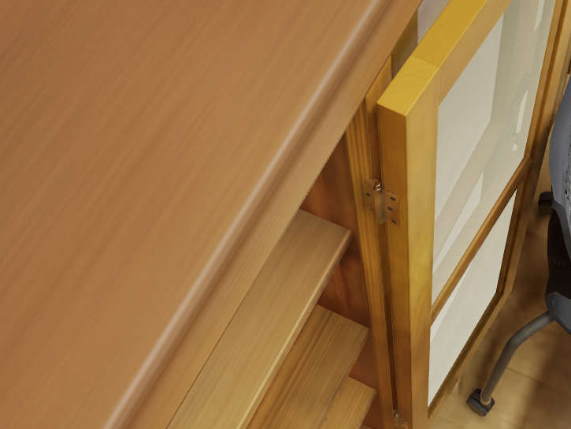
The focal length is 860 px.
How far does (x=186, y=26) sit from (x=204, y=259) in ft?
0.697

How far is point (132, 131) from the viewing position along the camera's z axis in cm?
65.7

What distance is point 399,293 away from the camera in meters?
1.062

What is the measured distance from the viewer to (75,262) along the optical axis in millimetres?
609

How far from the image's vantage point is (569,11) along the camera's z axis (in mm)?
1083

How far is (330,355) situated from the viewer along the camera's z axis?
1257 mm

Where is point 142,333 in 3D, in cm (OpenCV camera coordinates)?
(-9.6, 8.0, 57.6)

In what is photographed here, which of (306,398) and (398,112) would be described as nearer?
(398,112)

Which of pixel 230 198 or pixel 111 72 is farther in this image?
pixel 111 72

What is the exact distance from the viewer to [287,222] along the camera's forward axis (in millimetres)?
672

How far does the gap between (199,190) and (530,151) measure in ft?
2.809

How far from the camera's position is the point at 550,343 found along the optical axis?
2003 mm

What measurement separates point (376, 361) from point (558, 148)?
433 millimetres

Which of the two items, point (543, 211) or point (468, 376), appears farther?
point (543, 211)

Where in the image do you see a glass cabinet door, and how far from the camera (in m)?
(462, 100), 0.888 m

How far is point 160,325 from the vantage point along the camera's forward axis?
0.577m

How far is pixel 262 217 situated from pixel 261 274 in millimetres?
370

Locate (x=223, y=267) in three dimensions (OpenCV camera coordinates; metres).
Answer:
(-0.043, 0.037, 0.599)
